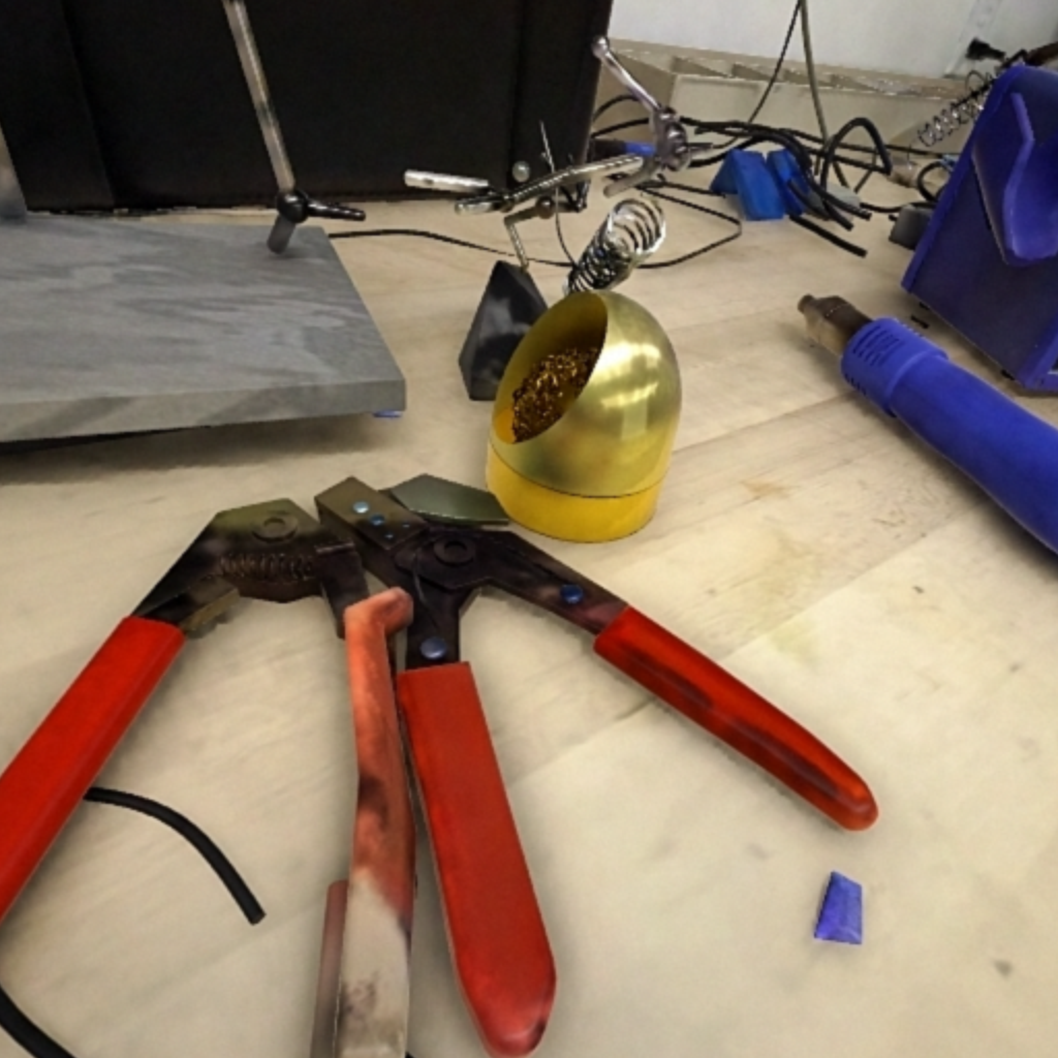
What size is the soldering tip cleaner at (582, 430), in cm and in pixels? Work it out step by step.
True size: about 8.1 cm
Edge pixels: (558, 538), (614, 291)
Size in the image = sqrt((614 - 558)^2 + (538 - 291)^2) = 253 px
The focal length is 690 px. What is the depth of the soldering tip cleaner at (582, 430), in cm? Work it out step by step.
Distance = focal length * true size / size in the image = 690 * 8.1 / 253 = 22.1 cm
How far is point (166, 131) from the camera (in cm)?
36.4
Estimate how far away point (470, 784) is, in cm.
15.4
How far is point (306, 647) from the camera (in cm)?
18.9
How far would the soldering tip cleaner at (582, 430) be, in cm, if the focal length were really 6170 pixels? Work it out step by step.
Distance = focal length * true size / size in the image = 6170 * 8.1 / 253 = 197.5 cm
